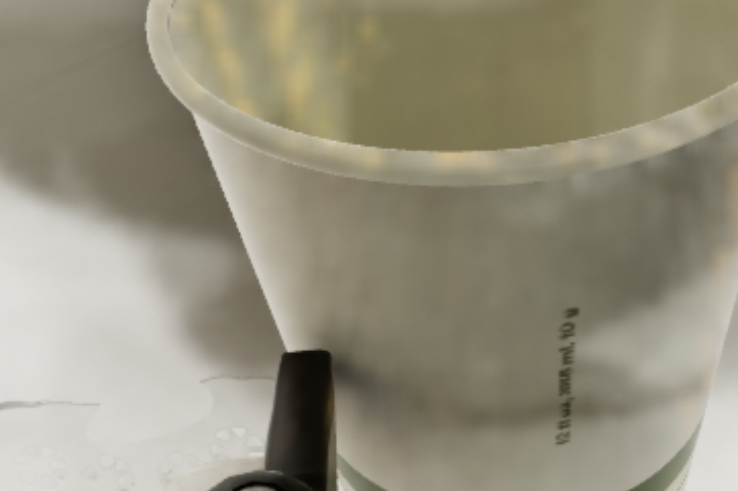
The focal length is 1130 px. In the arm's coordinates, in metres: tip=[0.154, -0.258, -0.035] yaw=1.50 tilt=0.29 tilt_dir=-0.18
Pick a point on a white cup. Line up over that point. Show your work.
White cup: at (504, 121)
Where the gripper would land: (534, 187)
Gap right in the image ≈ -0.007 m
Gap up in the image ≈ 0.014 m
Image right, in the arm's axes = (cos(yaw), sin(yaw)) = (cos(1.50), sin(1.50)) = (0.071, 0.997)
Image up, in the arm's axes = (-sin(yaw), cos(yaw)) = (-0.997, 0.071)
Move = gap right × image right + gap up × image up = -0.007 × (0.071, 0.997) + 0.014 × (-0.997, 0.071) = (-0.014, -0.006) m
New position = tip + move = (0.154, -0.258) + (-0.014, -0.006) = (0.140, -0.264) m
Length of the move = √((-0.014)² + (-0.006)²) = 0.015 m
Lined up before moving (within 0.02 m)? 0.015 < 0.02, so yes
